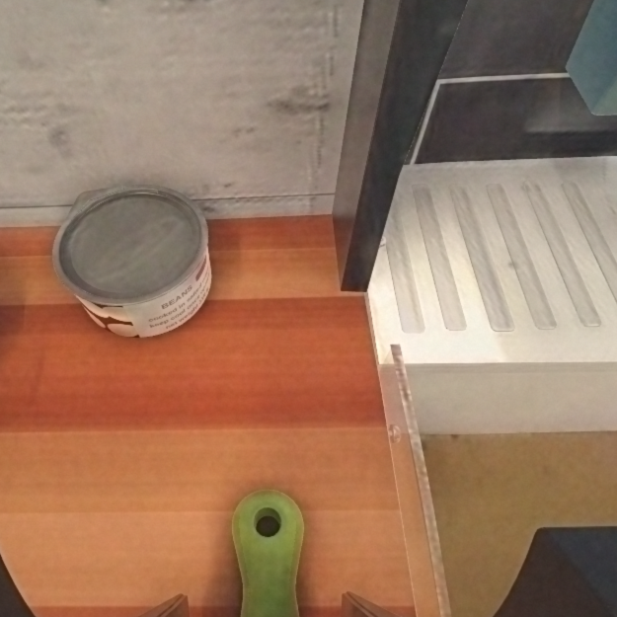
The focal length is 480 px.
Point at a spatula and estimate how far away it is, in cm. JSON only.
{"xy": [275, 559], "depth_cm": 14.5}
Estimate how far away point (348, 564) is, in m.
0.159
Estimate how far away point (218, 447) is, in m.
0.181
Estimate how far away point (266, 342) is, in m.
0.204
